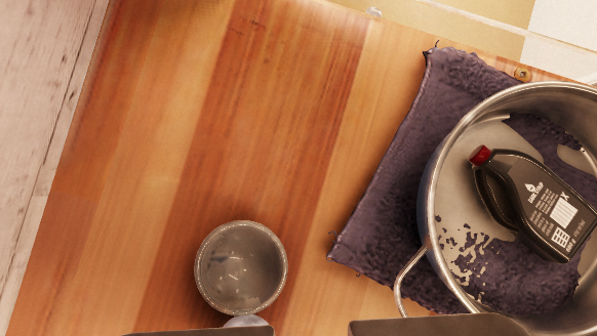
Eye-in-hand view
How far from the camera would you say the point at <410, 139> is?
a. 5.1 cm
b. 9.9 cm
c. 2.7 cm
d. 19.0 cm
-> d
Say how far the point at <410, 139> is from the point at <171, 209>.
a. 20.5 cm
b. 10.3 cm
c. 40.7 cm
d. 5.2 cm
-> b
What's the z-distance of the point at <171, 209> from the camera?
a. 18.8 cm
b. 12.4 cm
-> a
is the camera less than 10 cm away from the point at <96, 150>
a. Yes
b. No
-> b
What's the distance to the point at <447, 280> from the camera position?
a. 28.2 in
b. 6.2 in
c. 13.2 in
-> b
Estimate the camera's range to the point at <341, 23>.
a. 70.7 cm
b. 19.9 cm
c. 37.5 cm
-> b
